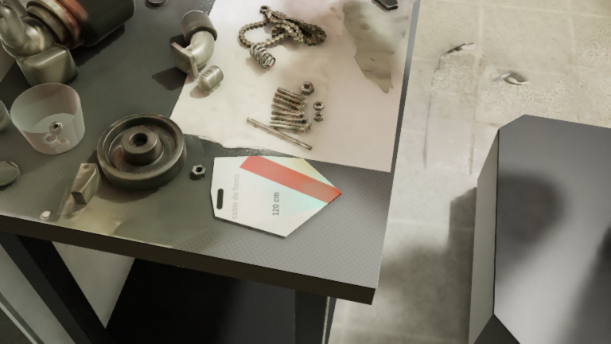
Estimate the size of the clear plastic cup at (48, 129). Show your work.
True size ≈ 8.2 cm
Edges: (41, 84), (53, 154)
Size in the image = √((53 − 41)² + (154 − 84)²) = 71 px
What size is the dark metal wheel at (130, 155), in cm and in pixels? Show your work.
True size ≈ 9.4 cm
Edges: (101, 166), (184, 138)
Size in the image = √((184 − 101)² + (166 − 138)²) = 88 px
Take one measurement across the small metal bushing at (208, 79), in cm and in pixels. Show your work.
True size ≈ 3.5 cm
Edges: (199, 88), (220, 69)
Size in the image = √((220 − 199)² + (88 − 69)²) = 28 px
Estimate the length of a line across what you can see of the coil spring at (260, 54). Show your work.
True size ≈ 3.7 cm
Edges: (251, 45), (272, 66)
Size in the image = √((272 − 251)² + (66 − 45)²) = 30 px
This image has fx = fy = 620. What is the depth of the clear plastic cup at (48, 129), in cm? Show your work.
Depth = focal length × true size ÷ size in the image = 620 × 8.2 ÷ 71 = 71.6 cm
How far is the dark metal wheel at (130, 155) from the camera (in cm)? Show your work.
Depth = focal length × true size ÷ size in the image = 620 × 9.4 ÷ 88 = 66.2 cm
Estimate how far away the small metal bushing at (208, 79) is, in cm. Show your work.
Depth = focal length × true size ÷ size in the image = 620 × 3.5 ÷ 28 = 77.5 cm
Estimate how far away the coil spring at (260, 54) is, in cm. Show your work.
Depth = focal length × true size ÷ size in the image = 620 × 3.7 ÷ 30 = 76.5 cm
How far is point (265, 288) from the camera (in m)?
1.260
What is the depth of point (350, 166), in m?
0.703
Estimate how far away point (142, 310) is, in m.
1.227
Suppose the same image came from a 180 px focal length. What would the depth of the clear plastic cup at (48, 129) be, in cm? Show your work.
Depth = focal length × true size ÷ size in the image = 180 × 8.2 ÷ 71 = 20.8 cm
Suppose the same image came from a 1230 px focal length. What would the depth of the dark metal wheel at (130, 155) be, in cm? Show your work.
Depth = focal length × true size ÷ size in the image = 1230 × 9.4 ÷ 88 = 131.4 cm
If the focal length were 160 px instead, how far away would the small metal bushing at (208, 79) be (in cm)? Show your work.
Depth = focal length × true size ÷ size in the image = 160 × 3.5 ÷ 28 = 20.0 cm
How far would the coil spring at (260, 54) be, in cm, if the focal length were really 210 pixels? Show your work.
Depth = focal length × true size ÷ size in the image = 210 × 3.7 ÷ 30 = 25.9 cm
